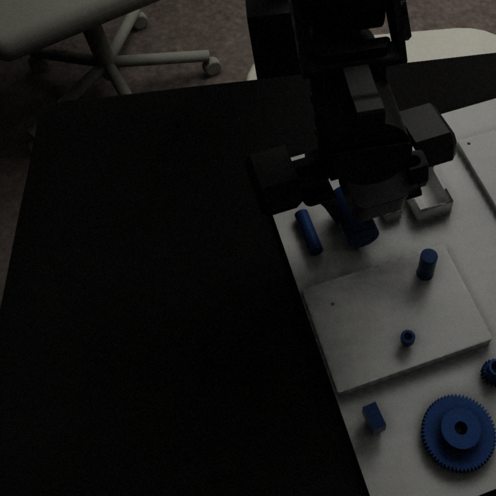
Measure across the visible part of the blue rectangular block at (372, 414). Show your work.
Actual size ~ 2.5 cm
Edges: (368, 404), (380, 432)
Size in pixels = sqrt((380 - 368)**2 + (432 - 404)**2) = 30 px
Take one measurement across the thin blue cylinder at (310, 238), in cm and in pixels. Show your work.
Actual size ~ 5.2 cm
Edges: (299, 209), (317, 255)
Size in pixels = sqrt((317 - 299)**2 + (255 - 209)**2) = 49 px
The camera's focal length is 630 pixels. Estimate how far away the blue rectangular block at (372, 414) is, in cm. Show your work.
Distance from the camera = focal length * actual size / size in pixels = 630 * 2.5 / 30 = 52.5 cm
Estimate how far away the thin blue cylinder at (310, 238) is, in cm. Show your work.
Distance from the camera = focal length * actual size / size in pixels = 630 * 5.2 / 49 = 66.9 cm
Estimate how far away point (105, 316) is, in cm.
62.6
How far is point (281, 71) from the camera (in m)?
0.965
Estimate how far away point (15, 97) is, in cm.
186.5
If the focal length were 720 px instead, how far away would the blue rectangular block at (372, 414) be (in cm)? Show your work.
Distance from the camera = focal length * actual size / size in pixels = 720 * 2.5 / 30 = 60.0 cm
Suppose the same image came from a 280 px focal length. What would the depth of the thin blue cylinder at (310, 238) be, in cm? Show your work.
Distance from the camera = focal length * actual size / size in pixels = 280 * 5.2 / 49 = 29.7 cm
